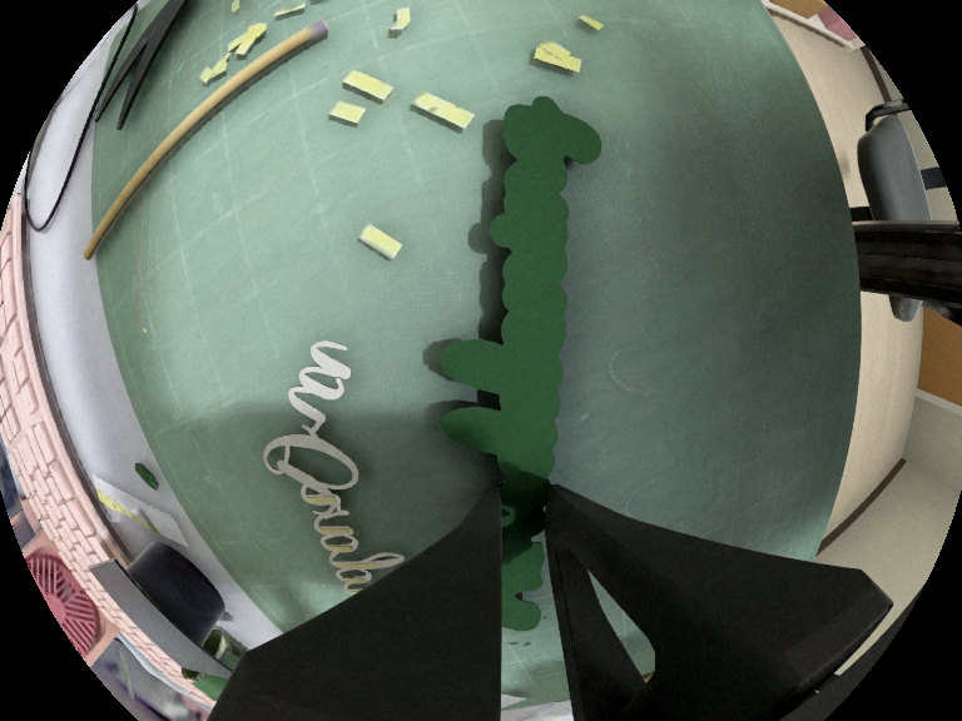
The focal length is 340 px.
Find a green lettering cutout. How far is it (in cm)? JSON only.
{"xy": [520, 442], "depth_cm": 7.9}
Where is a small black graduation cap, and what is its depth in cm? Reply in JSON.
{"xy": [162, 572], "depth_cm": 8.7}
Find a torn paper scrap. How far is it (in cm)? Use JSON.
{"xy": [115, 495], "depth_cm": 9.5}
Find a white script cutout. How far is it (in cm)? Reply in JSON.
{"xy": [347, 533], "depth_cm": 9.2}
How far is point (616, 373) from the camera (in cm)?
8.5
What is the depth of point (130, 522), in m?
0.102
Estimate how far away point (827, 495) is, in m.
0.103
